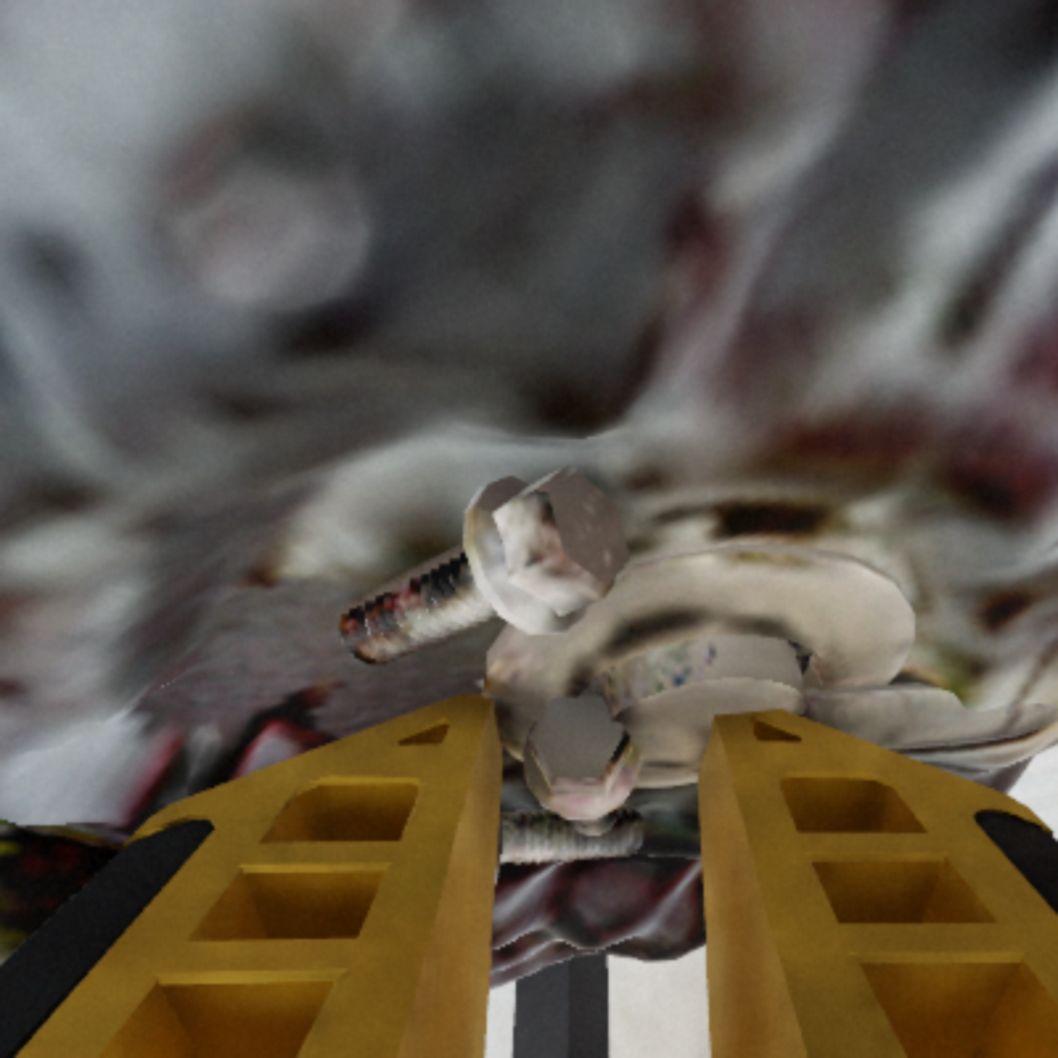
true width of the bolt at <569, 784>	0.013 m
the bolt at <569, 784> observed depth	0.082 m
